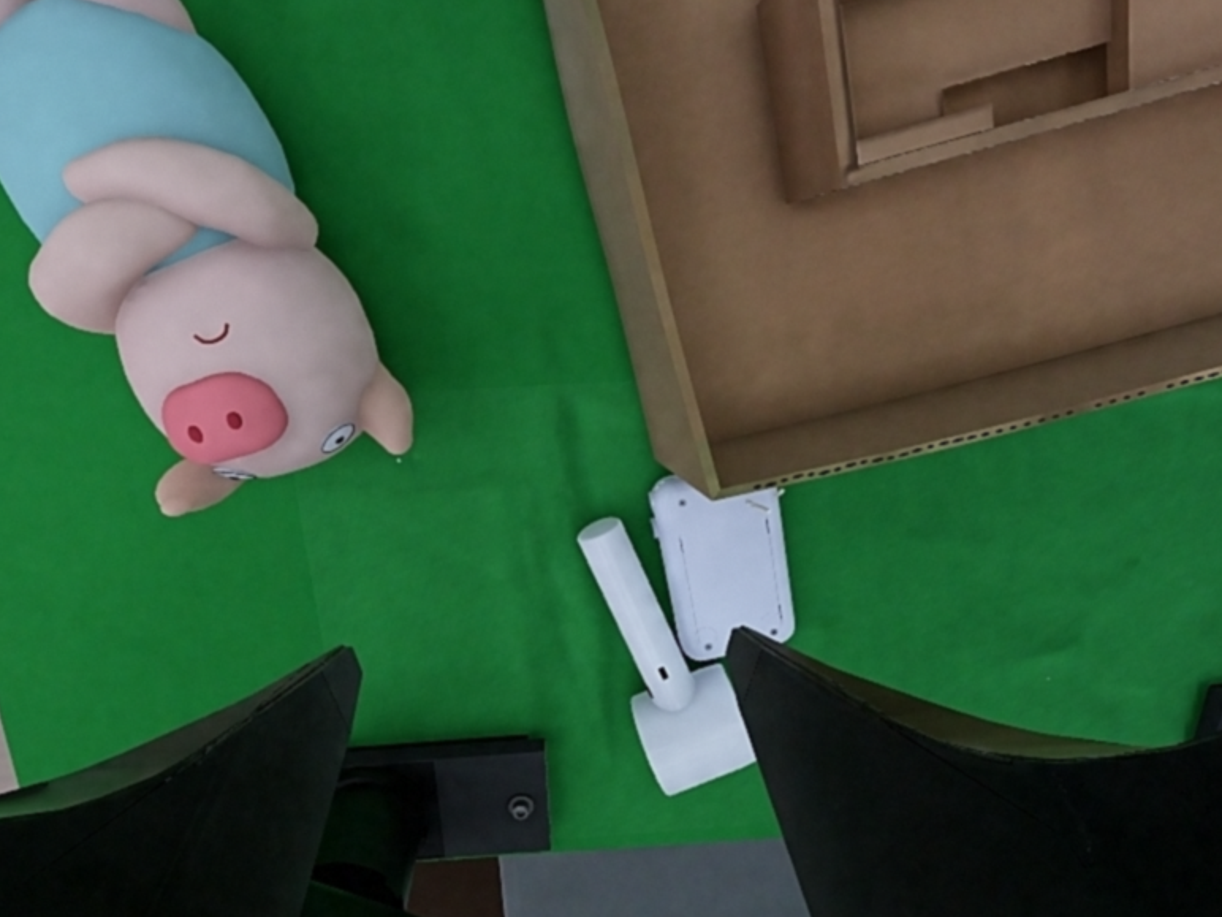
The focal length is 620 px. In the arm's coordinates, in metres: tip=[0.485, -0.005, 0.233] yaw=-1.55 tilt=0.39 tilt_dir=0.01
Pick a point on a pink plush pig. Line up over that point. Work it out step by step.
Pink plush pig: pixel (92, 117)
Spot straight below the gripper: (539, 431)
Error right in the picture ≈ -0.138 m
Error up in the picture ≈ 0.127 m
Picture right, in the arm's axes = (cos(yaw), sin(yaw)) = (cos(-1.55), sin(-1.55)) = (0.021, -1.000)
Picture up, in the arm's axes = (-sin(yaw), cos(yaw)) = (1.000, 0.021)
Move = error right × picture right + error up × picture up = -0.138 × (0.021, -1.000) + 0.127 × (1.000, 0.021) = (0.124, 0.141) m
Goal = tip + move = (0.485, -0.005) + (0.124, 0.141) = (0.609, 0.136) m
Length of the move = √(0.124² + 0.141²) = 0.188 m
Lined up before the move (within 0.02 m)? 0.188 ≥ 0.02, so no
